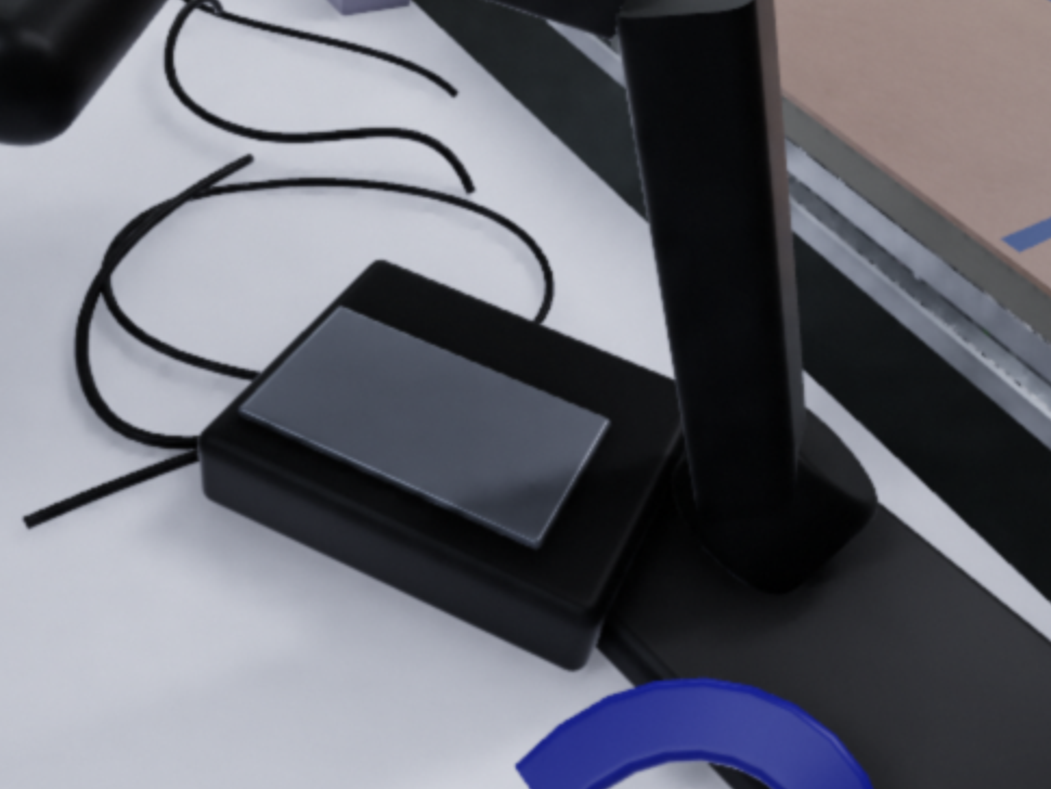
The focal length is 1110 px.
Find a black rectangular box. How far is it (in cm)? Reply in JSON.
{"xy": [354, 365], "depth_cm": 40.2}
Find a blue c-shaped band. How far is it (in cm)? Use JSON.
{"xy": [698, 729], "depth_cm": 30.7}
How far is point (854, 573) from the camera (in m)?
0.393
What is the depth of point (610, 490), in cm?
38.3
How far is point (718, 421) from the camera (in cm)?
34.0
